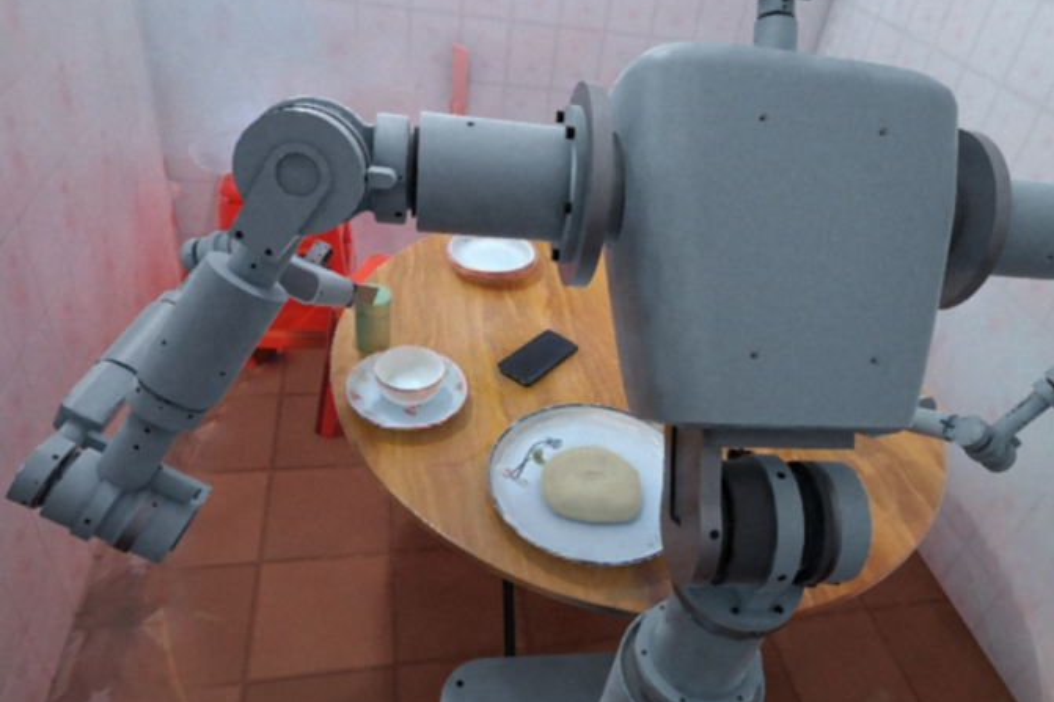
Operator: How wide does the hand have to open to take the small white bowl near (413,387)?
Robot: ~0.12 m
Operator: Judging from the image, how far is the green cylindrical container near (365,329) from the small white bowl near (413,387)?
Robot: ~0.14 m
